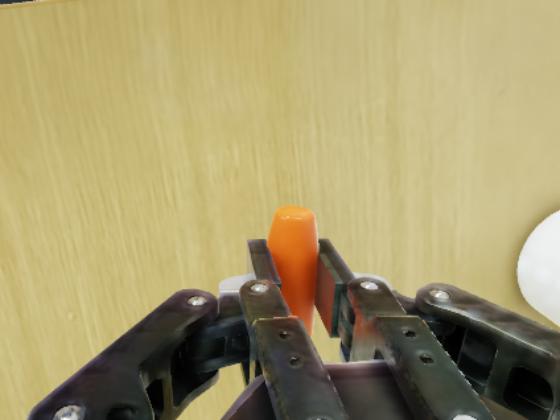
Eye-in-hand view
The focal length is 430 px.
Do you think the spot at pixel column 213, row 60 or the spot at pixel column 546, row 71 is closer to the camera?
spot at pixel column 213, row 60
Straight-line distance, the spot at pixel column 185, row 140 to the spot at pixel column 82, row 8? In inches, please.
3.2
Which is nearest the camera out of the spot at pixel column 82, row 8 and the spot at pixel column 406, row 264?
spot at pixel column 82, row 8
How far is it from the spot at pixel column 440, row 19 over to the spot at pixel column 213, row 60? In inches, please.
5.0
Find the distance between the spot at pixel column 440, row 19 and the camera. In inches, please.
10.2
How far apart are the spot at pixel column 431, row 386 and the spot at pixel column 546, row 71 in real space, point to point? In inches, please.
10.0
